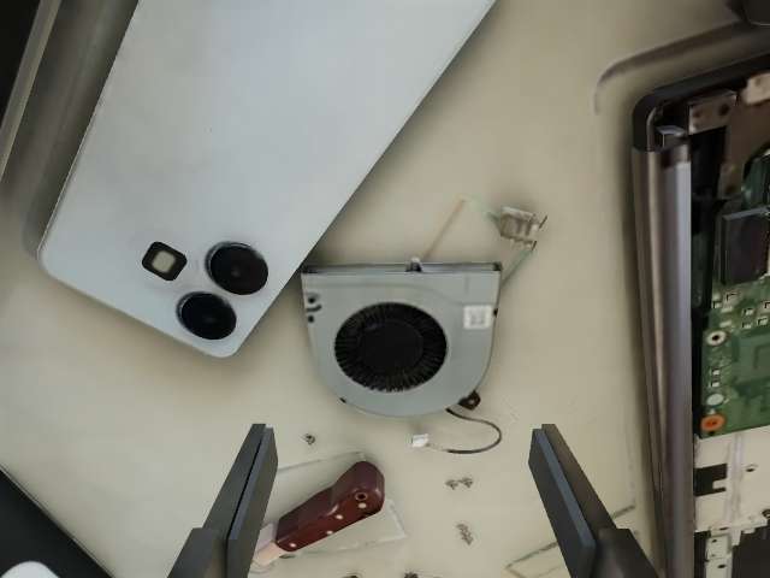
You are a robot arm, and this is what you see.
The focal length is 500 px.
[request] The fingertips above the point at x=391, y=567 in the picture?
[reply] yes
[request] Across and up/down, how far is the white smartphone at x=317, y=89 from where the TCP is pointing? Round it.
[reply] 2 centimeters left; 10 centimeters up
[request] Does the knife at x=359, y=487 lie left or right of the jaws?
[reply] left
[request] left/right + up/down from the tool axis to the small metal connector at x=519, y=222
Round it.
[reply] 4 centimeters right; 6 centimeters up
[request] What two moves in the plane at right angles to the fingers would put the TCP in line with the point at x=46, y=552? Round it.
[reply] 18 centimeters left; 11 centimeters down
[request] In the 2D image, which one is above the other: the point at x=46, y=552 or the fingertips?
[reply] the fingertips
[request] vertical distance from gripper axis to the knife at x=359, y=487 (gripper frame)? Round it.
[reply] 6 centimeters down
